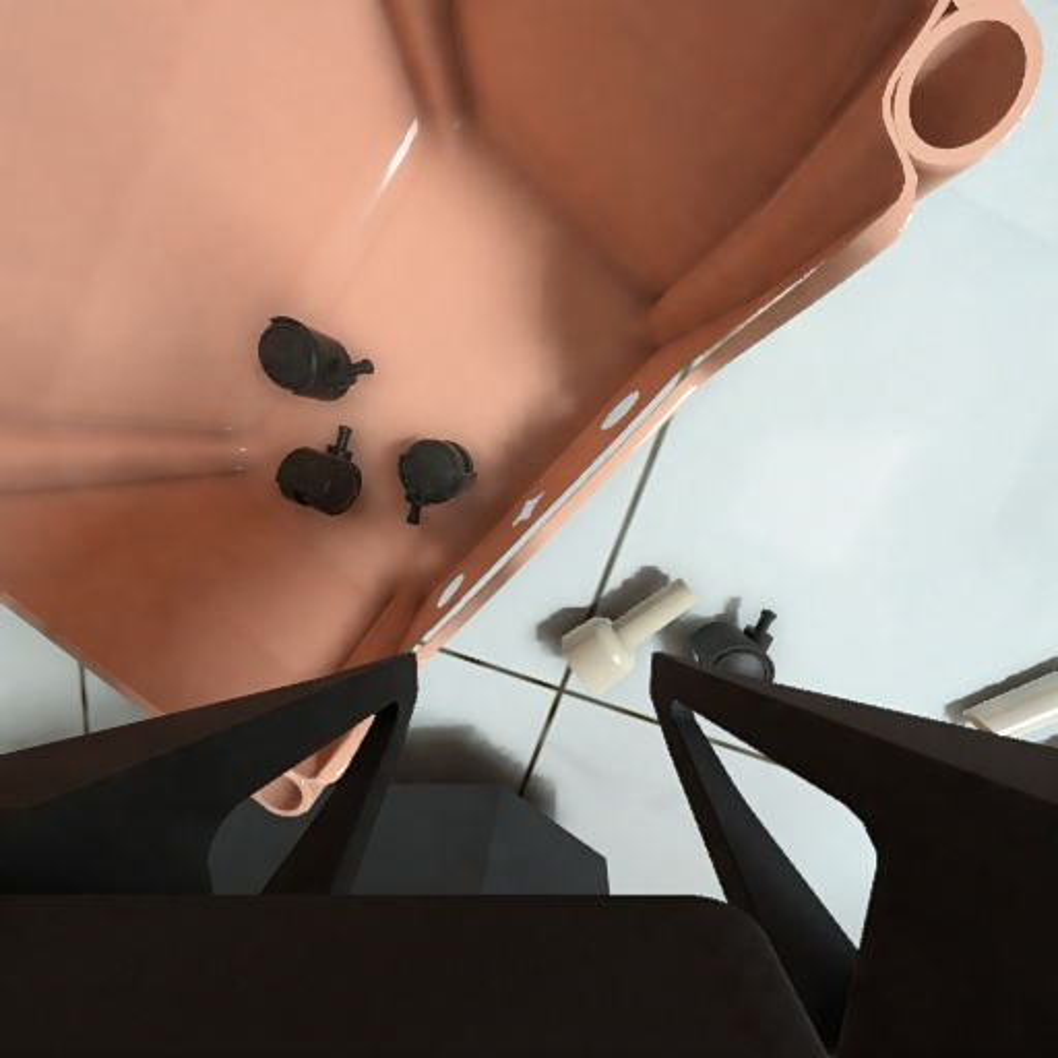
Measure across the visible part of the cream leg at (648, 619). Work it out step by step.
Physical size ~ 8.5 cm
Edges: (572, 671), (692, 591)
Size in pixels = sqrt((692 - 572)**2 + (671 - 591)**2) = 144 px
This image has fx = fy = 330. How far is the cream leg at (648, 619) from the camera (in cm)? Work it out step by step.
Depth = focal length * physical size / size in pixels = 330 * 8.5 / 144 = 19.5 cm
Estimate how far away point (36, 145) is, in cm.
10.5
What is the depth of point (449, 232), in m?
0.183
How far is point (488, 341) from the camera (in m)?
0.194
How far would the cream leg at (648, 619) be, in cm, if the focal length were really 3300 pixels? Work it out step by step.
Depth = focal length * physical size / size in pixels = 3300 * 8.5 / 144 = 194.8 cm
